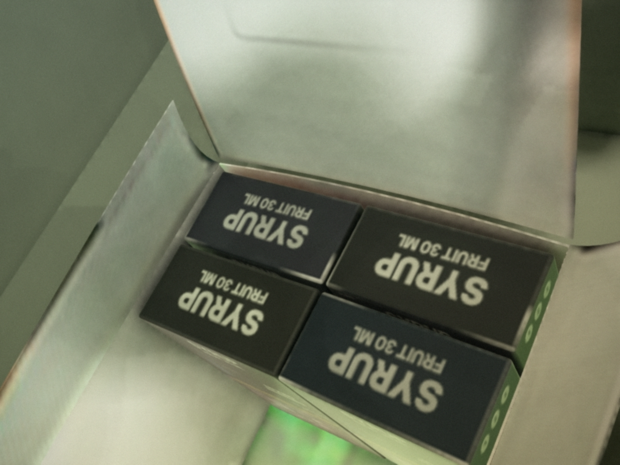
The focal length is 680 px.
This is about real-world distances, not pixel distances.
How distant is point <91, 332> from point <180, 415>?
5.4 centimeters
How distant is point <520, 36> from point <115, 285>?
12.6 centimeters
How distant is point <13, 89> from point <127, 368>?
11.0 centimeters
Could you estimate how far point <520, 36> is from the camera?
13.1 centimeters
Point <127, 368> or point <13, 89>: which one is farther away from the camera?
point <13, 89>
